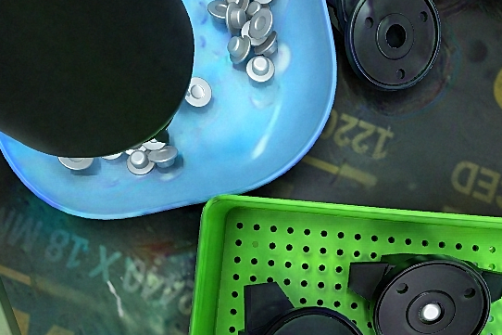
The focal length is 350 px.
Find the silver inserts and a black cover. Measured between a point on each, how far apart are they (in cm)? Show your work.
Silver inserts: at (259, 22), depth ≈ 15.5 cm
Black cover: at (371, 7), depth ≈ 14.8 cm
Difference in the image plane ≈ 4.7 cm
Depth difference = 15.5 - 14.8 = 0.7 cm
Distance = √(difference in the image plane² + depth difference²) = √(4.7² + 0.7²) = 4.8 cm
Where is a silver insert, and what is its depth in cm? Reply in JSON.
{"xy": [240, 46], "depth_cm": 15.6}
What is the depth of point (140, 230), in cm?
16.3
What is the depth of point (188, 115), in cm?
16.4
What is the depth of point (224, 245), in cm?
14.9
